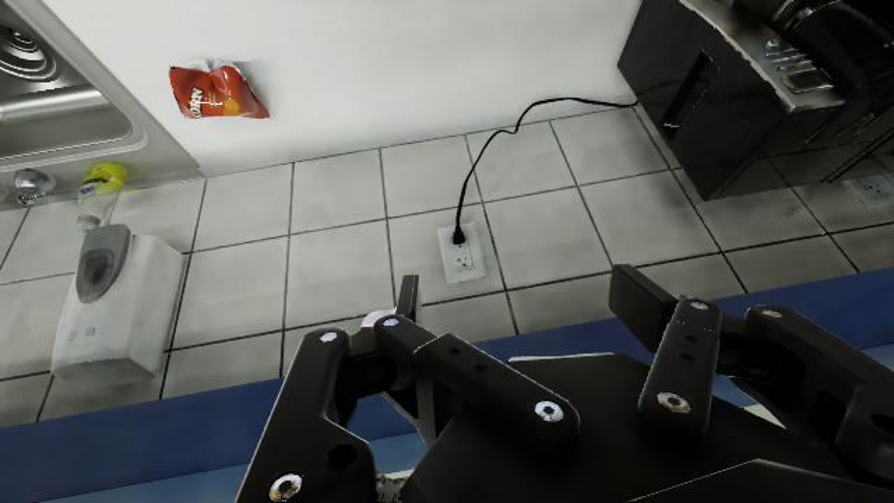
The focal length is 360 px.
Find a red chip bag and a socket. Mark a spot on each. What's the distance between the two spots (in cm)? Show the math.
Red chip bag: at (220, 83), depth: about 60.6 cm
Socket: at (468, 254), depth: about 68.0 cm
Offset across the image: about 51.3 cm
Depth offset = 68.0 - 60.6 = 7.4 cm
Total distance = sqrt(offset across the image^2 + depth offset^2) = sqrt(51.3^2 + 7.4^2) = 51.8 cm
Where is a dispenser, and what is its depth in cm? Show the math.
Pixel: (99, 256)
Edges: (87, 304), (113, 225)
Size in pixels = sqrt((113 - 87)^2 + (304 - 225)^2) = 83 px
True size: about 14.0 cm
Depth = focal length * true size / size in pixels = 360 * 14.0 / 83 = 60.7 cm
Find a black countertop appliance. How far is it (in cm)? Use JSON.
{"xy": [771, 132], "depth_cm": 44.9}
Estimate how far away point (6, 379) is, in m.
0.63
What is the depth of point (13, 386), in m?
0.62
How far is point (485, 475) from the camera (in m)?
0.07
